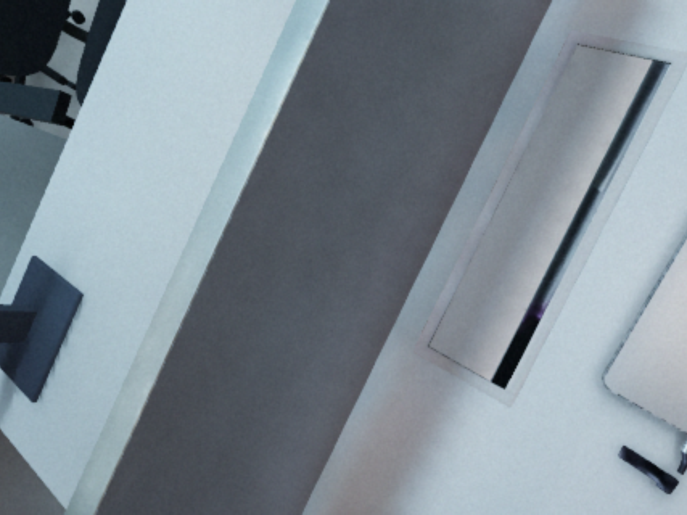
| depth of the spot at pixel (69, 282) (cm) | 75.3 |
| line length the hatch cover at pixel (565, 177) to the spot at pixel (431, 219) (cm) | 15.3 |
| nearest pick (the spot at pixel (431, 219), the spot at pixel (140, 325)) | spot at pixel (431, 219) |
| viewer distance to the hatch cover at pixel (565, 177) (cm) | 43.8 |
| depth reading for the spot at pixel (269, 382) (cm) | 27.8 |
